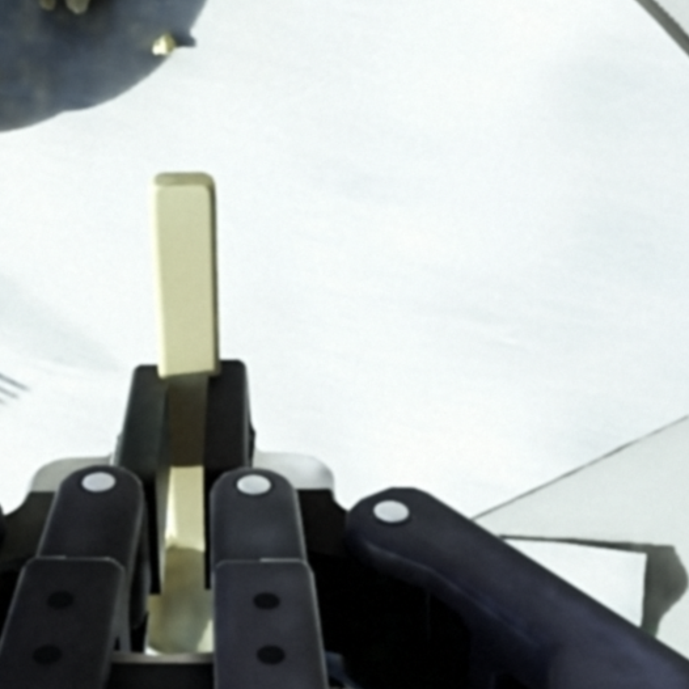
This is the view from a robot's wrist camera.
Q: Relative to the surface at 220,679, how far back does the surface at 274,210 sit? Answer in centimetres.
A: 17.1 cm
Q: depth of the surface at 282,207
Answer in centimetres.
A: 30.1 cm
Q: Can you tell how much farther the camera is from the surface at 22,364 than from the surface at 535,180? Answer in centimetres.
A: 8.0 cm
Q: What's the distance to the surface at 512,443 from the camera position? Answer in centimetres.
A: 34.9 cm
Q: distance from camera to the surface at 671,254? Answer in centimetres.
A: 29.2 cm
